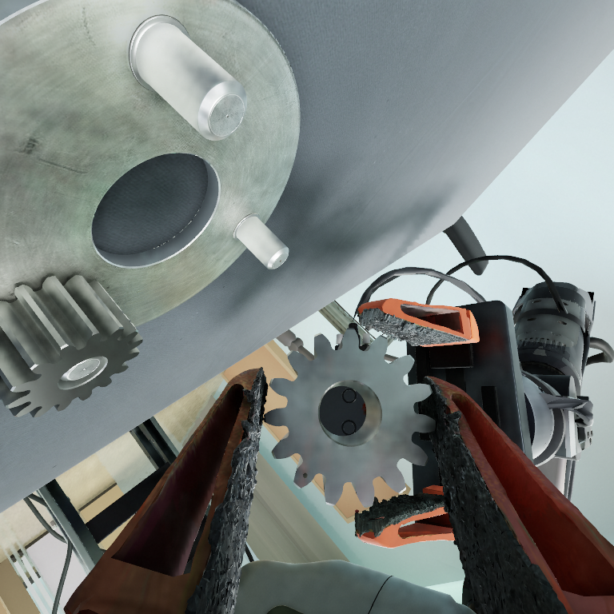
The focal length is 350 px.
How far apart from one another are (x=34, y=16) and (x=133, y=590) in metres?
0.097

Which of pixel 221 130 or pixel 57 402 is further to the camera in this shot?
pixel 57 402

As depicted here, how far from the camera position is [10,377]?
98mm

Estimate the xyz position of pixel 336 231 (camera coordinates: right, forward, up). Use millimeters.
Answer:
(27, 314, 67)

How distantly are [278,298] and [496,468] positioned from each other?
274 millimetres

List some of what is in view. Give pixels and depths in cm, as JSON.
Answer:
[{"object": "gear", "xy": [68, 328], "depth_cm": 10.8}]

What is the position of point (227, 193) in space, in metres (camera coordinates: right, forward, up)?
(-0.033, 0.147, 0.047)

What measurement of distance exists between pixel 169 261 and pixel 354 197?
176 millimetres

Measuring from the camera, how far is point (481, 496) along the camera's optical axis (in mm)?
61

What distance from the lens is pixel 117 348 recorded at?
12.1 centimetres

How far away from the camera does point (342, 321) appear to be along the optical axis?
4.377 feet

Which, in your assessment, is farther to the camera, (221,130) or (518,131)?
(518,131)

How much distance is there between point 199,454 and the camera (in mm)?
71

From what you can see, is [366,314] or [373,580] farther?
[373,580]

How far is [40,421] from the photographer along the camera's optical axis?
0.190 m

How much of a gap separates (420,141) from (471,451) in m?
0.291

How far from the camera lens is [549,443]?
0.673 feet

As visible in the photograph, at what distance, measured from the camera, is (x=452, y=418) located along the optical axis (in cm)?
7.6
